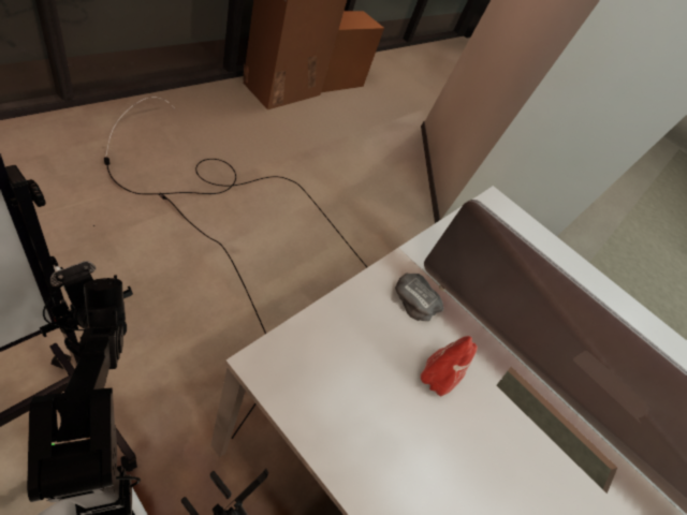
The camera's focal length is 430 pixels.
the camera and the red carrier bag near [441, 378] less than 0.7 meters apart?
Nope
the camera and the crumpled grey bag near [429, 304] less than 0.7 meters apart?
Nope
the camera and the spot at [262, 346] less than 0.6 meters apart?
Nope
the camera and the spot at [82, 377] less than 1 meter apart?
Yep
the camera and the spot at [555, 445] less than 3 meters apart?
Yep
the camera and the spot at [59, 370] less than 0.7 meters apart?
Nope
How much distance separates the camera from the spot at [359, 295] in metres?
1.280
